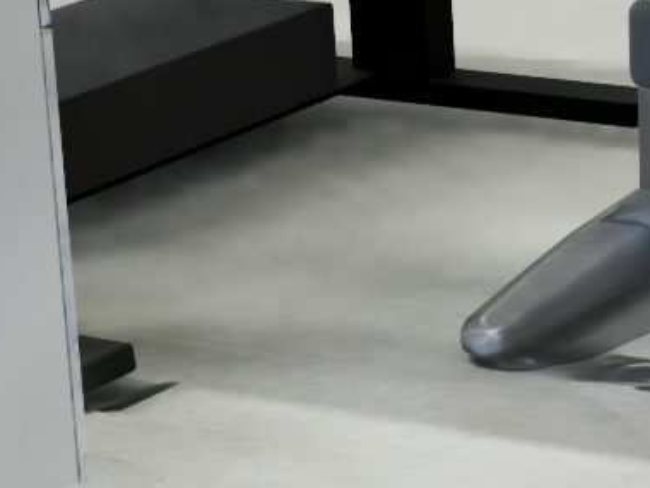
The difference in camera distance, the spot at pixel 360,40 minus the grey panel near 70,355, is 1.17 metres.
Judging by eye, the spot at pixel 490,303 is 2.45 metres from the camera.
The spot at pixel 236,105 has a depth from the camera of 2.96 metres.
The spot at pixel 236,105 and the grey panel near 70,355 sit about 0.99 metres from each other.
The estimated depth of the spot at pixel 103,14 from the camera is 3.08 metres.
The spot at pixel 644,137 is at a depth of 2.63 metres.
The distance from the camera to the spot at pixel 613,283 is 2.52 metres.
